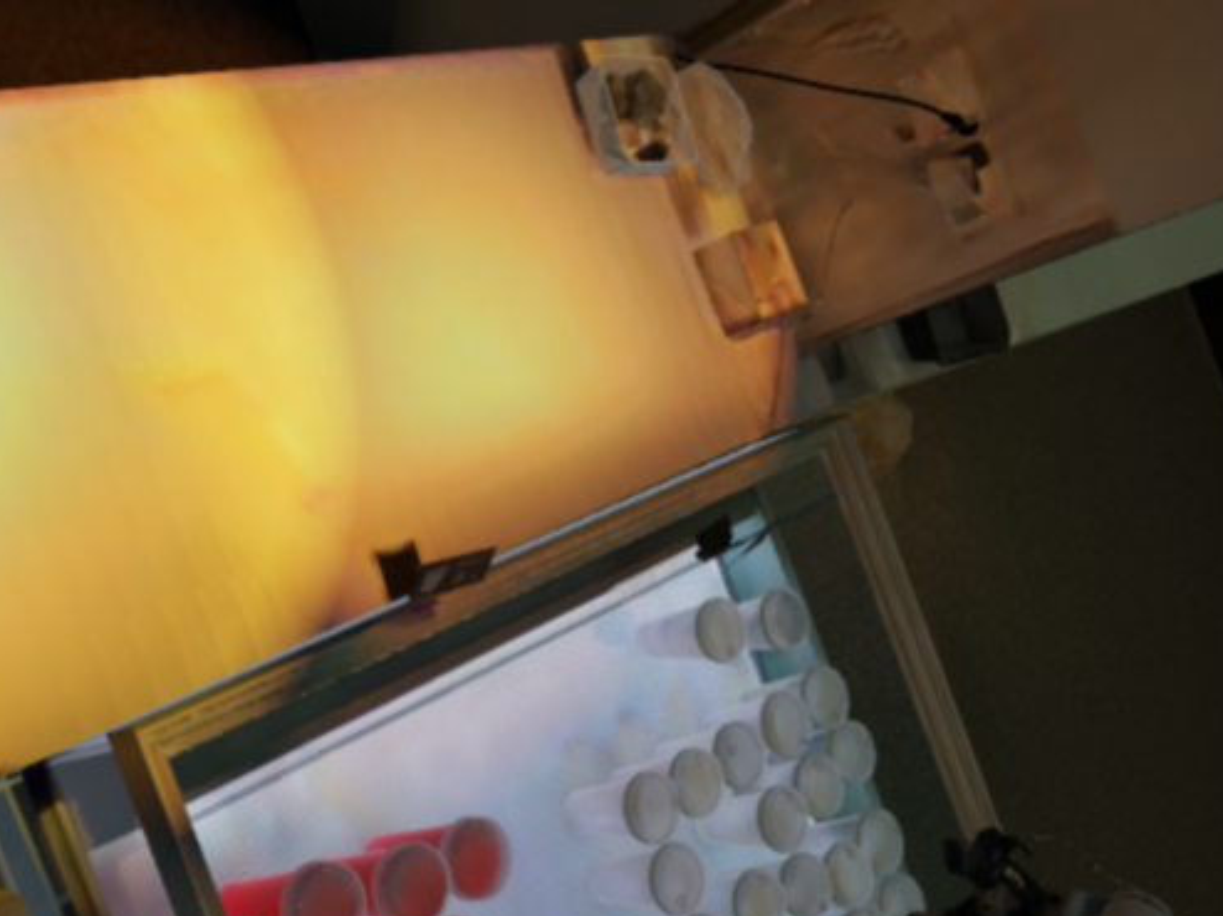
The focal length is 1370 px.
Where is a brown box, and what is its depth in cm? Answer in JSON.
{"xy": [761, 248], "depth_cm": 179.3}
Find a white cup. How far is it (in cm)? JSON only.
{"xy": [699, 776], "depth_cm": 180.4}
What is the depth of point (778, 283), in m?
1.788
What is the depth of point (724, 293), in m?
1.789
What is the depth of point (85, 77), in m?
2.296
